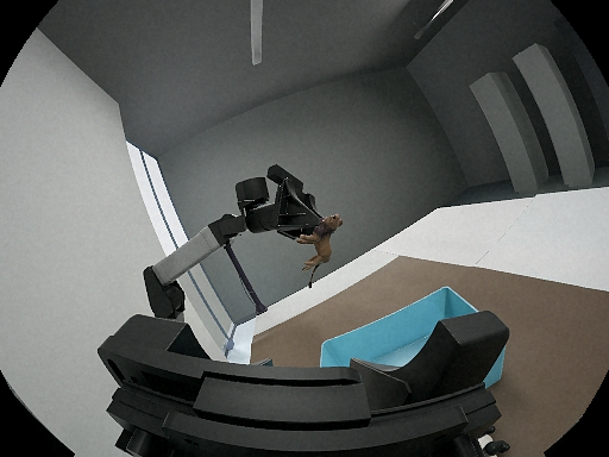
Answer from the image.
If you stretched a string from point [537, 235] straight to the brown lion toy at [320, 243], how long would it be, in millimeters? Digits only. 738
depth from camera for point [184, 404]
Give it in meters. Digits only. 0.032
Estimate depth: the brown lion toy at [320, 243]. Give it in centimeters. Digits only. 38.1
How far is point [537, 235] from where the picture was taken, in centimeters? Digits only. 47.9
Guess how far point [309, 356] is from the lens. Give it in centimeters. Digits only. 62.9
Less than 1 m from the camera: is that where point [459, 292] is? Yes.
